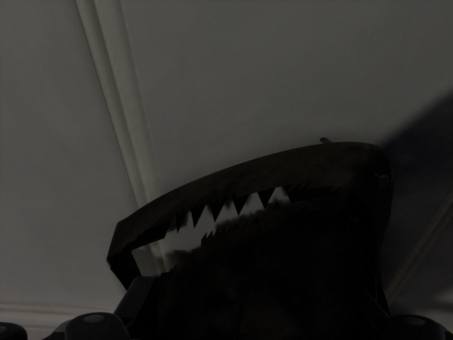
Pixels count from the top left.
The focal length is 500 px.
Question: With 100 millimetres more along my pointing direction, would I still be short of the point at (443, 250)? Format: JSON
Answer: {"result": false}

Question: With 40 millimetres more along my pointing direction, would I still be short of the point at (353, 218)? Format: JSON
Answer: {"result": false}

Question: With 30 millimetres more along my pointing direction, would I still be short of the point at (101, 121)? Format: JSON
Answer: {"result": false}

Question: Is the gripper lined up with the point at (353, 218) to within 30 millimetres? Format: JSON
Answer: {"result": false}

Question: If the end effector should aim straight at the point at (101, 121), what in-plane move is needed in mm? Format: JSON Count right and up as positive.
Answer: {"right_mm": -47, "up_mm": 57}

Question: Determine the left-right offset of the point at (443, 250) from the fingertips. [mm] Format: JSON Count right as positive.
Answer: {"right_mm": 88}

Question: Up or down from the gripper's aim in the wrist cam: how far to the point at (443, 250) in mm? Format: JSON Count up as positive.
Answer: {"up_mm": 3}

